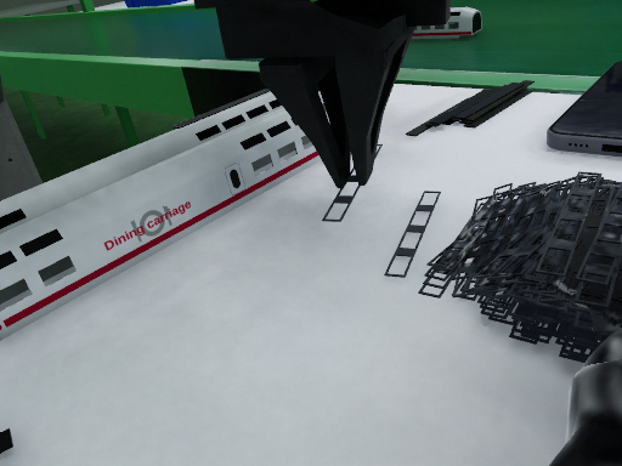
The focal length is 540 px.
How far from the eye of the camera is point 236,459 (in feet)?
0.55

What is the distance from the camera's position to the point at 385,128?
1.347 feet

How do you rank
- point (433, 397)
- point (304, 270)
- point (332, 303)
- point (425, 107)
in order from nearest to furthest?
point (433, 397), point (332, 303), point (304, 270), point (425, 107)

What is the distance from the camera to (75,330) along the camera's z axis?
24.3 cm

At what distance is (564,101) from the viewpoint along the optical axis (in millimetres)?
399

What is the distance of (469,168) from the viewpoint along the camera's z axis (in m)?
0.33

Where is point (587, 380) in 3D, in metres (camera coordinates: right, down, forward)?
(0.056, 0.030, 0.110)

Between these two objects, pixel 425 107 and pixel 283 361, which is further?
pixel 425 107

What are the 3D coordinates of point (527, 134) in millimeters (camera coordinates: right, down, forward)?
(143, -65, 357)

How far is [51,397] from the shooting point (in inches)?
8.15

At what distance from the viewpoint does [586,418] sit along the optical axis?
0.10 m

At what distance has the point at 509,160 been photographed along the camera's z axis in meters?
0.33

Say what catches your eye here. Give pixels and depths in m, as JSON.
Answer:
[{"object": "white train car shell", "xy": [123, 209], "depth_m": 0.275}, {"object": "black window strip", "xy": [350, 198], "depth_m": 0.266}]

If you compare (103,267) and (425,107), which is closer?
(103,267)

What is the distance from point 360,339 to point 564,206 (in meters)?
0.10

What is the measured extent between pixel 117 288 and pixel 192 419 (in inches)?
4.20

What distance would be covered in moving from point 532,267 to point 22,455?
187 millimetres

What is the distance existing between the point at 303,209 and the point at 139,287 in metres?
0.10
